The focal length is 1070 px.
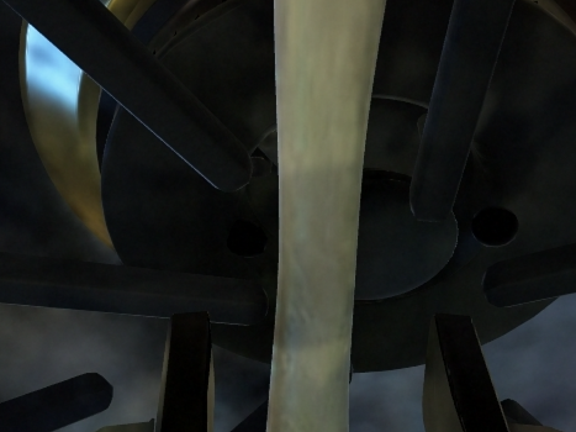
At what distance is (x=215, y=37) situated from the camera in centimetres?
20.3

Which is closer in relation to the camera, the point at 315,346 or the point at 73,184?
the point at 315,346

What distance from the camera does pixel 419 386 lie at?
33.5 cm

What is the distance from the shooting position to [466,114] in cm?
17.4

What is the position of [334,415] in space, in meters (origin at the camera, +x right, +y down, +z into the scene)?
(0.009, 0.039, 0.210)

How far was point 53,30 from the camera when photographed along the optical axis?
161mm

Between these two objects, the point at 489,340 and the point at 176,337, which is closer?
the point at 176,337

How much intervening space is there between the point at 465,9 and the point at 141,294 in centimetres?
8.0

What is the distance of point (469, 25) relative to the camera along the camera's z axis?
16.3 cm

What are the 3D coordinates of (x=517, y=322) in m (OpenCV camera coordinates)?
(0.055, 0.026, 0.258)

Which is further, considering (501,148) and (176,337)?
(501,148)

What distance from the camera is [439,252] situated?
225 millimetres

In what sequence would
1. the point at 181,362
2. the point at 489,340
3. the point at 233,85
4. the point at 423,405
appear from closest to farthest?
the point at 181,362 < the point at 423,405 < the point at 233,85 < the point at 489,340

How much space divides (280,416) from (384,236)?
43 mm

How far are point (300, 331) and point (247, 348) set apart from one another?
0.068 m

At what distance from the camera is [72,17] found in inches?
6.30

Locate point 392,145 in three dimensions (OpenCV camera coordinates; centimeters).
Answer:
(2.3, -1.5, 23.5)

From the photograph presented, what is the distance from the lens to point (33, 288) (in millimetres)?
197

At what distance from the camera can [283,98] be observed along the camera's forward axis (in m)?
0.168

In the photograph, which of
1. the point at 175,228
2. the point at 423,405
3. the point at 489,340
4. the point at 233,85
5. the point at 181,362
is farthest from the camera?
the point at 489,340

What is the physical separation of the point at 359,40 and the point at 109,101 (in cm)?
8.6

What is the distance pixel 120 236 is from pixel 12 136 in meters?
0.050

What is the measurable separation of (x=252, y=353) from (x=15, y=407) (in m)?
0.063
